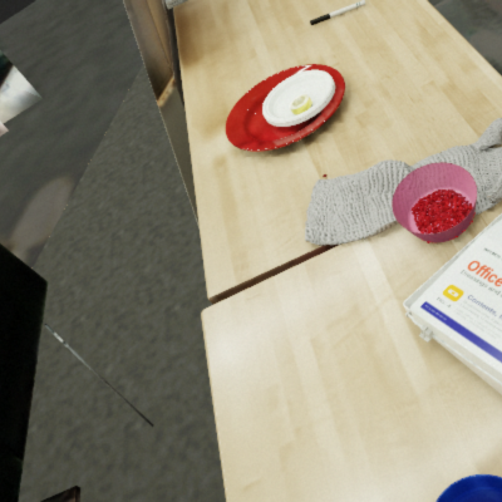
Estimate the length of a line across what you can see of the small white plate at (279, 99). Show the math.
True size ≈ 15.3 cm
Edge pixels: (263, 115), (333, 81)
Size in the image = √((333 − 263)² + (115 − 81)²) = 78 px
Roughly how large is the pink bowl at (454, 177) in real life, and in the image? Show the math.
True size ≈ 11.9 cm
Edge pixels: (391, 202), (476, 202)
Size in the image = 476 − 391 = 85 px
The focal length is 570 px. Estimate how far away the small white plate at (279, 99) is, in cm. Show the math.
Distance from the camera = focal length × true size ÷ size in the image = 570 × 15.3 ÷ 78 = 111.8 cm
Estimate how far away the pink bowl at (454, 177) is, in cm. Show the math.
Distance from the camera = focal length × true size ÷ size in the image = 570 × 11.9 ÷ 85 = 79.8 cm
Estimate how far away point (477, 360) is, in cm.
61.8
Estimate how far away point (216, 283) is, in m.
0.931
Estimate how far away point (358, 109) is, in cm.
108.3
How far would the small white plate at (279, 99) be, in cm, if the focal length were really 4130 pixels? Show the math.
Distance from the camera = focal length × true size ÷ size in the image = 4130 × 15.3 ÷ 78 = 810.1 cm
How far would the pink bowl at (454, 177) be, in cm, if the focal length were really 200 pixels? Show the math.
Distance from the camera = focal length × true size ÷ size in the image = 200 × 11.9 ÷ 85 = 28.0 cm
